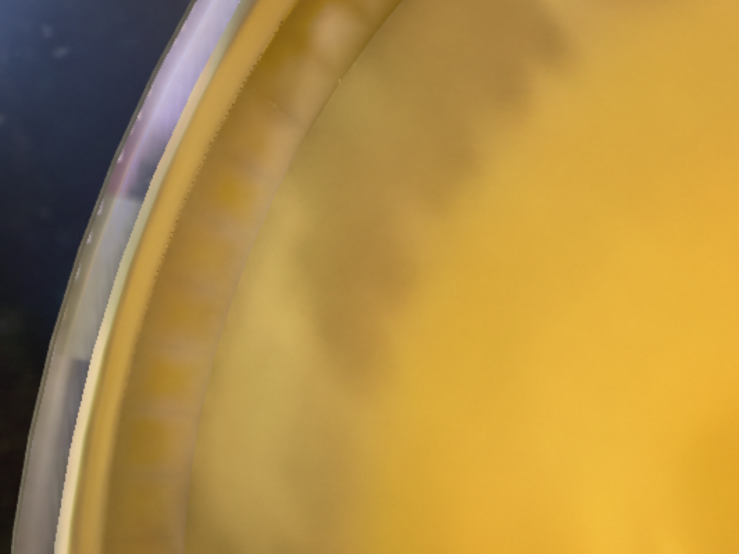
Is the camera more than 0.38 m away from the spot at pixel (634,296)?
no
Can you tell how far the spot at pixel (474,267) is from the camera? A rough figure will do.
0.18 m
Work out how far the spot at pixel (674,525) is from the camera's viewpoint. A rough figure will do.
0.19 m
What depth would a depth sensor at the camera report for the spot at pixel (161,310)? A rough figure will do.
0.17 m
